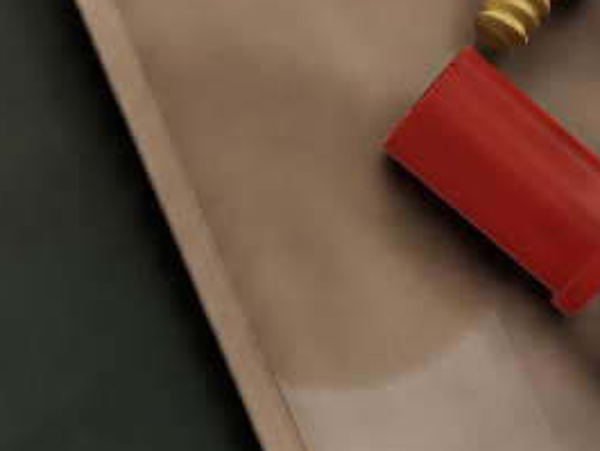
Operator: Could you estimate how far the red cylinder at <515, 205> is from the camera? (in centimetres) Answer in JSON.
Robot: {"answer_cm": 83}
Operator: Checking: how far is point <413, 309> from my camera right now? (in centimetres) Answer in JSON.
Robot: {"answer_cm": 83}
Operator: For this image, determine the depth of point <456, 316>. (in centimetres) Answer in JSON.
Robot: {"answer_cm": 84}
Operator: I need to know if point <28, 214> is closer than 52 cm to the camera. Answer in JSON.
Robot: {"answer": false}
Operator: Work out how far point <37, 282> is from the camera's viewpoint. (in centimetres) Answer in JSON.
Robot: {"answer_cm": 80}
